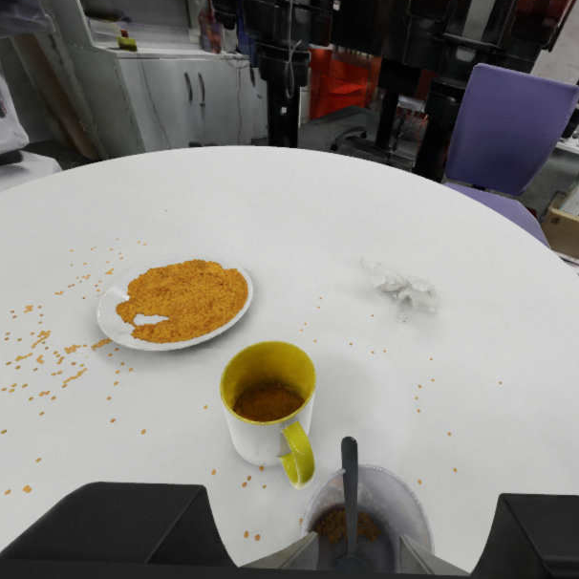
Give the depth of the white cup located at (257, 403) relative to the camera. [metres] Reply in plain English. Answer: The white cup located at (257, 403) appears at a camera distance of 0.321 metres.
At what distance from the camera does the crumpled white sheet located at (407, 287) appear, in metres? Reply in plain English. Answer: The camera sees the crumpled white sheet located at (407, 287) at a depth of 0.453 metres.
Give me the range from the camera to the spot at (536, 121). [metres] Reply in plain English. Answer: The spot at (536, 121) is at a depth of 1.040 metres.
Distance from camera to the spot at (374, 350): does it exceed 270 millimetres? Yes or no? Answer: Yes.
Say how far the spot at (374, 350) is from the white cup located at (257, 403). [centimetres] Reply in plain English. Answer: The direct distance between the spot at (374, 350) and the white cup located at (257, 403) works out to 17.5 centimetres.
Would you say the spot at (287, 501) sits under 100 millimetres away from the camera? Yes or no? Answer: No.
